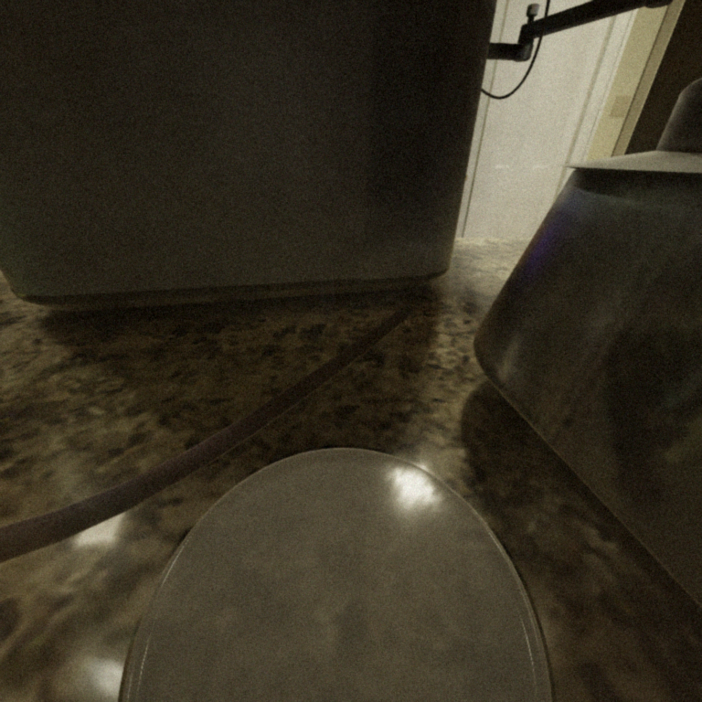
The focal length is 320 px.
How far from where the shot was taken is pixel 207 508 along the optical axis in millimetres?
83

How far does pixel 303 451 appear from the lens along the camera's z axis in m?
0.100

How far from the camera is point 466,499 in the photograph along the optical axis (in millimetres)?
86

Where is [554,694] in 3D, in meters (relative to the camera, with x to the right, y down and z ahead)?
(0.035, 0.060, 0.055)

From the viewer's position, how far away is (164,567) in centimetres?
7.1

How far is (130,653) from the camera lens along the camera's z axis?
59 millimetres

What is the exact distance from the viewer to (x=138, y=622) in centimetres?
6.3

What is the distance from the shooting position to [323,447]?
3.98 inches

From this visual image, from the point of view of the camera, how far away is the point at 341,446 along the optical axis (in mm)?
101

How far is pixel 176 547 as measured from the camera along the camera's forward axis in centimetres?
7.5
